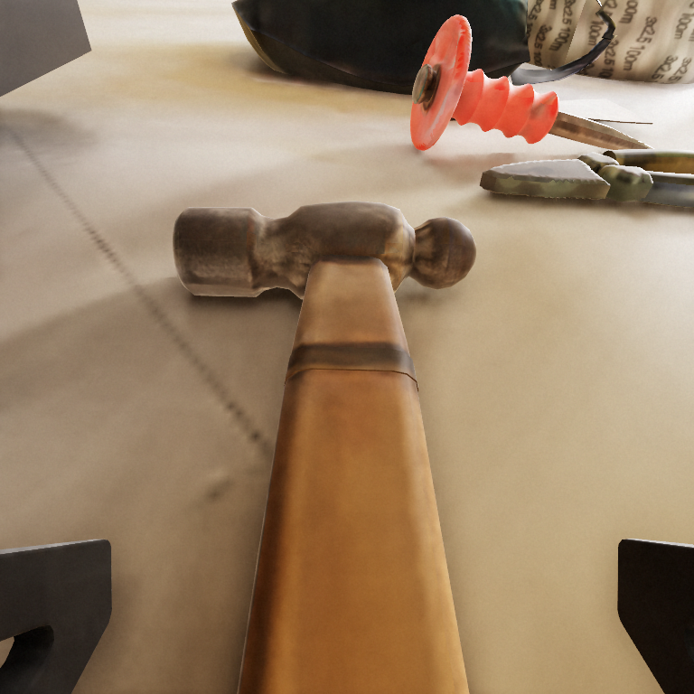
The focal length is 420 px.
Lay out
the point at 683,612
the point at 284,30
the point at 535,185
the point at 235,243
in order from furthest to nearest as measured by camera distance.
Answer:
the point at 284,30
the point at 535,185
the point at 235,243
the point at 683,612

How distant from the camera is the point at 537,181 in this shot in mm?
244

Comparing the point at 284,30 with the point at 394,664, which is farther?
the point at 284,30

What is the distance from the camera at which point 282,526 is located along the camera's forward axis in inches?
3.06

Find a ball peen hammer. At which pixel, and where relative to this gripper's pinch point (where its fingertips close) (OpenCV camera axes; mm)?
[389, 595], offset (4, 1, -5)

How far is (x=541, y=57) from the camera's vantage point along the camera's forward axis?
1.924ft

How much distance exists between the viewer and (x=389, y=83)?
423 mm

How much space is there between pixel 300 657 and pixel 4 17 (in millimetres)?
284

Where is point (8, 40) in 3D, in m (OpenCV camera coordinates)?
(-0.160, -0.145, 0.199)

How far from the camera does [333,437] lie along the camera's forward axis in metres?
0.091

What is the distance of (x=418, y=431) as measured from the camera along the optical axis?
0.314ft

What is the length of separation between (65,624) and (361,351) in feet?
0.251

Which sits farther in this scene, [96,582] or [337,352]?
[337,352]

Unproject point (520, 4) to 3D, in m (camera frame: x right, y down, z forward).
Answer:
(0.157, -0.309, 0.381)

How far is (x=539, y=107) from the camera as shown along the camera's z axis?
0.291 meters

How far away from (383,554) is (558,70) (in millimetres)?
520

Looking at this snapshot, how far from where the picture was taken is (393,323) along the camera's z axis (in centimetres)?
12.1

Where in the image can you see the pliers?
(670, 171)

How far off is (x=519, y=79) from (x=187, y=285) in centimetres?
42.6

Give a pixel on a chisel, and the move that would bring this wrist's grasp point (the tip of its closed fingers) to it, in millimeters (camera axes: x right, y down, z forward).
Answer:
[488,99], offset (92, -207, 209)
